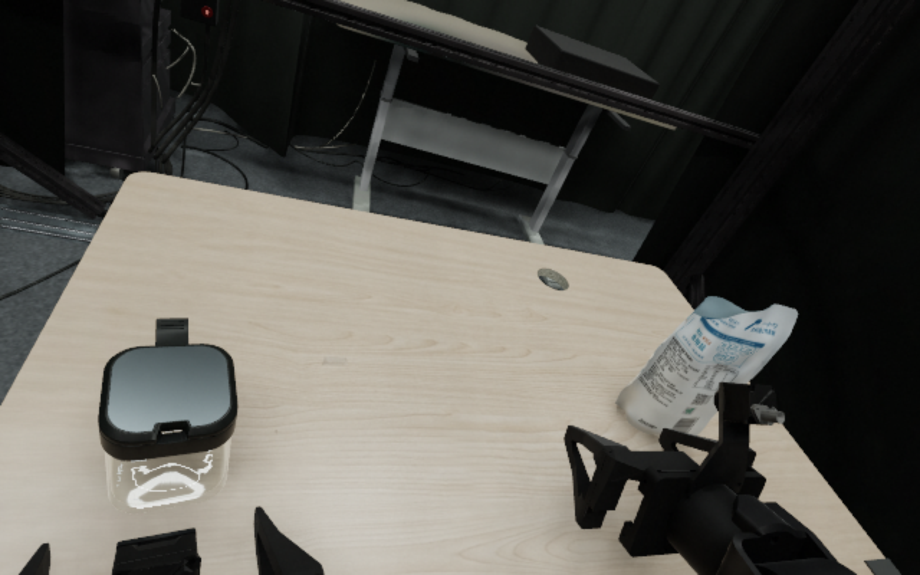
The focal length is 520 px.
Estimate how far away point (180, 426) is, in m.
0.306
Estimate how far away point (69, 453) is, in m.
0.355
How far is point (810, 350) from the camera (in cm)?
158.3
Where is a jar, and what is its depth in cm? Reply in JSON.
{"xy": [168, 385], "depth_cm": 32.0}
